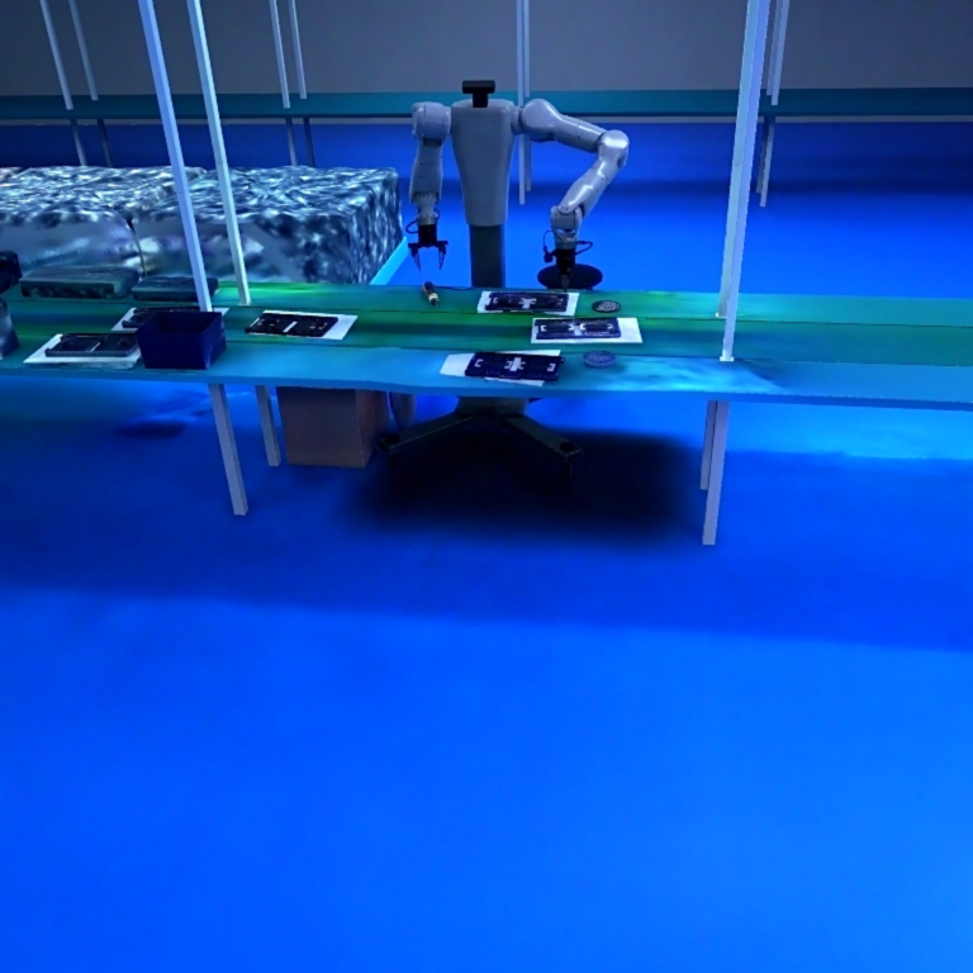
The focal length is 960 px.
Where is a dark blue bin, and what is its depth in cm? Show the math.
Location: (185, 350)
Endpoints: (136, 340), (225, 340)
Size in the image = 225 - 136 = 89 px
True size ≈ 27.2 cm
Distance from the camera = focal length · true size / size in the image = 960 · 27.2 / 89 = 293.4 cm
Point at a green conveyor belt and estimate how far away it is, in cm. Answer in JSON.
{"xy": [517, 328], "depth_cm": 321.3}
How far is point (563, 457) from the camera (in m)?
3.552
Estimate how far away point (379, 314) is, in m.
3.365
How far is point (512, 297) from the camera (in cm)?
343.4
